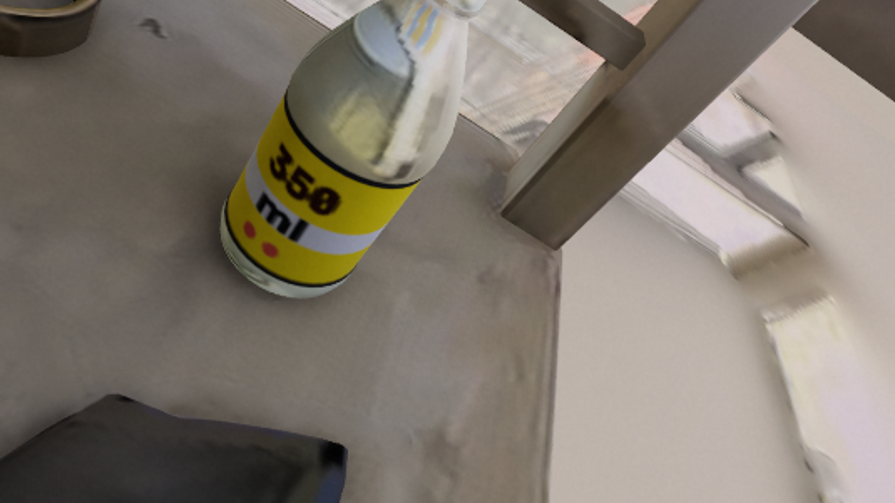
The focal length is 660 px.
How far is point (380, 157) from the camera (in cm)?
25.4
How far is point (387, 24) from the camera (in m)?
0.242
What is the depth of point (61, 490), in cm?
19.7
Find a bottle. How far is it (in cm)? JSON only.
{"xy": [402, 52], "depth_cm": 24.1}
